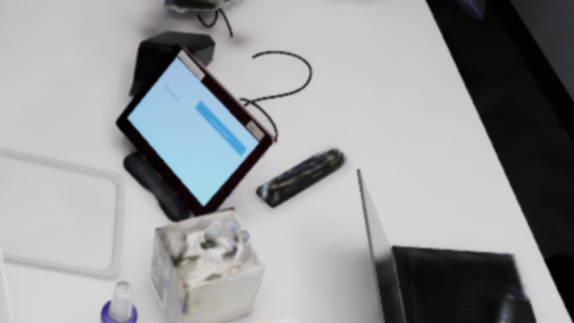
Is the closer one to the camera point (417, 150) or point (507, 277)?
point (507, 277)

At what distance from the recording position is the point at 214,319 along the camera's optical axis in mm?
1270

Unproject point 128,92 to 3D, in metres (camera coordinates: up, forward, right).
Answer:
(0.127, 1.582, -0.293)

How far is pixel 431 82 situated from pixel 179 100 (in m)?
0.631

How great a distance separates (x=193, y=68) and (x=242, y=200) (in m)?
0.241

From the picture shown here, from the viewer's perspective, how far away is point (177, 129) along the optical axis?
1400mm

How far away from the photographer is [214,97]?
1.375 meters

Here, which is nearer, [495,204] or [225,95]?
[225,95]

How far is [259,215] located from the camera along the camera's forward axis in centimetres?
145.7

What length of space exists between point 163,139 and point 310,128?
332mm

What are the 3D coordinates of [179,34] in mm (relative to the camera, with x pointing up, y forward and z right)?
(248, 1676, -211)

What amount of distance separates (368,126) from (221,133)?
40.5 cm

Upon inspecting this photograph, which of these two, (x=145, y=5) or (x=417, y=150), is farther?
(x=145, y=5)

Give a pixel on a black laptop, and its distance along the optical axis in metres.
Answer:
(464, 310), 1.407 metres

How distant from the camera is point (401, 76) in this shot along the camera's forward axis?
1798mm

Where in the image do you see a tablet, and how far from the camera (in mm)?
(174, 105), 1408 mm

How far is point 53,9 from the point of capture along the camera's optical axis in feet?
5.544

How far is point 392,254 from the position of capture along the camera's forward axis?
1456mm

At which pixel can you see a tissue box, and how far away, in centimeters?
(208,254), 120.0 centimeters

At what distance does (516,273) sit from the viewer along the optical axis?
1.487 m
